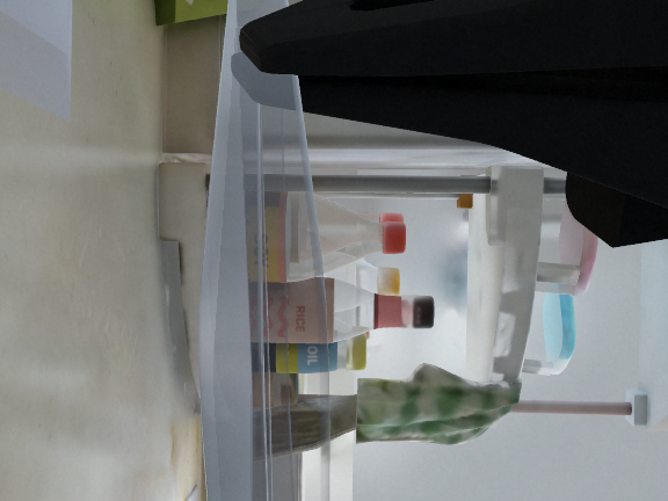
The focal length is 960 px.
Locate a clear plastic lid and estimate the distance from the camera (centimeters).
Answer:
(280, 354), 7.5 centimeters

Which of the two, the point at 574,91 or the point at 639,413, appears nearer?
the point at 574,91

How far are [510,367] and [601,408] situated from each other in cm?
22.2

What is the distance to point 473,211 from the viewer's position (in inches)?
41.91

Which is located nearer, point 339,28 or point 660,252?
point 339,28

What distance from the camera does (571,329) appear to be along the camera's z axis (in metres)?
0.960

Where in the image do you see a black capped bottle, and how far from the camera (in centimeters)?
(383, 310), 92.7 centimeters

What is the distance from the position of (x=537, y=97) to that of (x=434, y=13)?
0.018 m

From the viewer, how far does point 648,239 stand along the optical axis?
187mm

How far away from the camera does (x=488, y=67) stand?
0.123 meters

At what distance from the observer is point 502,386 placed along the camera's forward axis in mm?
929

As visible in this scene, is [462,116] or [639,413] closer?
[462,116]

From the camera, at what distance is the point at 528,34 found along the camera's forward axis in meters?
0.121

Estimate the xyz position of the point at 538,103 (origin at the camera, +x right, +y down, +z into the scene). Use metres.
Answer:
(0.027, -0.019, 0.127)

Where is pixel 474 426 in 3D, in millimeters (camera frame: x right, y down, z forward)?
(138, 173, 946)

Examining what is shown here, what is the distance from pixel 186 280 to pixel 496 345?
296 millimetres

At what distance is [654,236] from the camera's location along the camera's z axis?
0.187 meters

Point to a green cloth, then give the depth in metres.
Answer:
(438, 412), 0.942 metres

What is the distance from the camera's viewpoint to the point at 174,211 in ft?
2.781

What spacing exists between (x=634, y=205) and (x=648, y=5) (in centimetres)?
7.0
